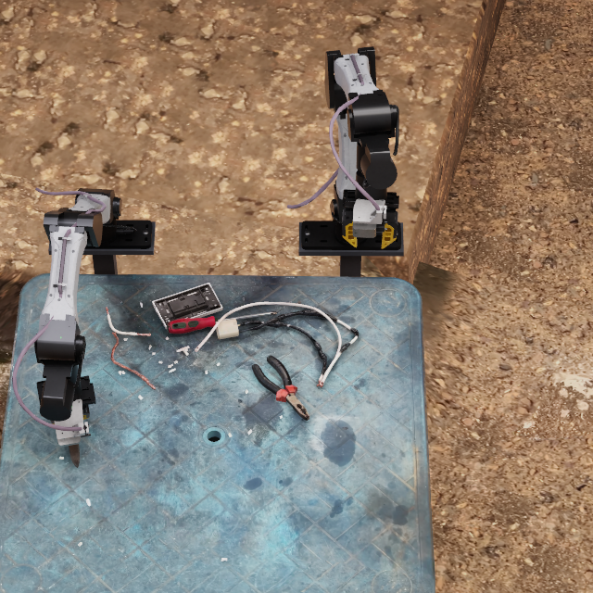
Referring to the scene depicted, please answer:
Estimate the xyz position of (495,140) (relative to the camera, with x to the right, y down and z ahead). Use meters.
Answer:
(0.513, -0.403, 5.623)

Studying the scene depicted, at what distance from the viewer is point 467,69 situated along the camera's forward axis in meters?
5.364

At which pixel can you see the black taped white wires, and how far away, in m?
(315, 343), 4.206 m

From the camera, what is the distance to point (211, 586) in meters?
3.858

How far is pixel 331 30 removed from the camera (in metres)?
5.431

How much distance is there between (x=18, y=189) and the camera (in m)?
5.072

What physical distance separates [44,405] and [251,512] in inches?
16.77

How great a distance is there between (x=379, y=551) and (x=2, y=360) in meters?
1.490

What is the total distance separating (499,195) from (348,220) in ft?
5.315

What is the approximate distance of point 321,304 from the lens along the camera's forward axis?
428.2cm

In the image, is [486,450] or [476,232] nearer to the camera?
[486,450]

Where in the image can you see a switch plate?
(197,296)

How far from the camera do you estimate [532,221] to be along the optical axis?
17.842 ft

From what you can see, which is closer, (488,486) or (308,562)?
(308,562)

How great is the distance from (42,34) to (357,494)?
6.261 feet

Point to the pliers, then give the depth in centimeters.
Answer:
(283, 397), 411.3 centimeters

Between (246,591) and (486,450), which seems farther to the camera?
(486,450)

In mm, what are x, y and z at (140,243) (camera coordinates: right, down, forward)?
(-312, -106, 4354)

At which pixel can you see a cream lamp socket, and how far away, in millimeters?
(223, 332), 4200 millimeters

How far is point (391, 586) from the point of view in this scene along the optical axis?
12.652 feet

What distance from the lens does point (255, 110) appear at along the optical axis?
5.247 meters
